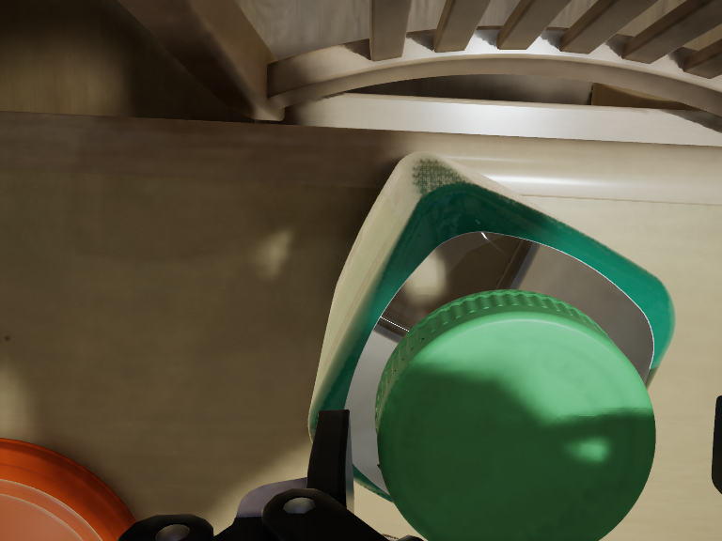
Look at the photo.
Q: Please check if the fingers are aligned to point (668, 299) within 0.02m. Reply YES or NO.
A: NO
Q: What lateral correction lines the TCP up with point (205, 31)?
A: 0.115m left
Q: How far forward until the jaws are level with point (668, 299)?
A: 0.019m
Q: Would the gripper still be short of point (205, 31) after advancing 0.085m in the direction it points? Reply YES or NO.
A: YES
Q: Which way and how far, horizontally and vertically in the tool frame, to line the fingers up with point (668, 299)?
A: 0.039m right, 0.025m up
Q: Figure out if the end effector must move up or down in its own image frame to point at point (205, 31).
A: Up
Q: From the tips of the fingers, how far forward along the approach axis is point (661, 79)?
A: 0.395m
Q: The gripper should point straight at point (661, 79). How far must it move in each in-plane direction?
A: 0.179m right, 0.095m up
